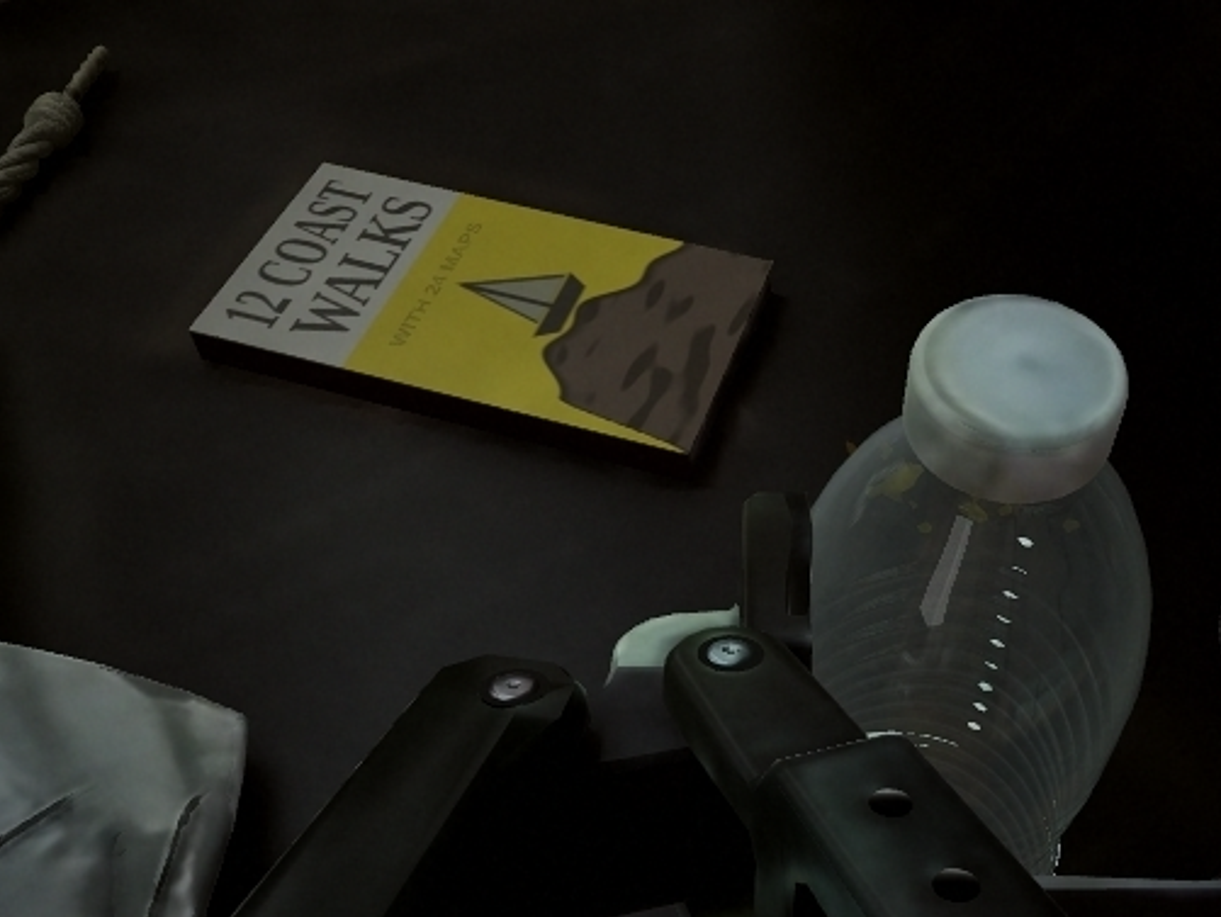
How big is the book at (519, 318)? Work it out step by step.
Actual size ≈ 17.6 cm
Edges: (250, 251), (736, 373)
Size in the image = √((736 - 250)² + (373 - 251)²) = 501 px
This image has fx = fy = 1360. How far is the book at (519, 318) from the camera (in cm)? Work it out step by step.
Depth = focal length · actual size / size in the image = 1360 · 17.6 / 501 = 47.8 cm
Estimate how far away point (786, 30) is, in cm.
58.4
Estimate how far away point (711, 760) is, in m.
0.109
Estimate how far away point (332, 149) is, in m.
0.527
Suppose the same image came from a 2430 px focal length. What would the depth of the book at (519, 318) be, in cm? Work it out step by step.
Depth = focal length · actual size / size in the image = 2430 · 17.6 / 501 = 85.4 cm
